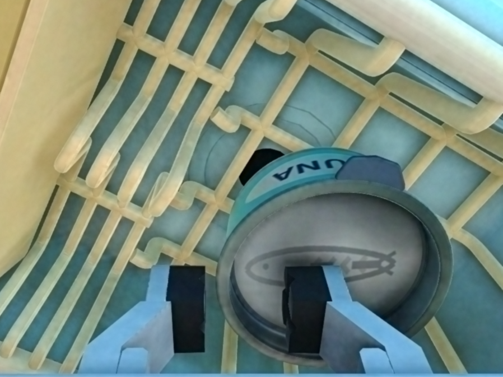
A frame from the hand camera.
[INFO] point (79, 254) L/R of the jaws: left
[INFO] Up/down to aim the gripper at point (464, 337) (camera frame): down
[INFO] three-part TCP move to point (435, 192) (mm): 66 right, 8 up and 38 forward
[INFO] point (79, 254) depth (from camera) (mm): 186
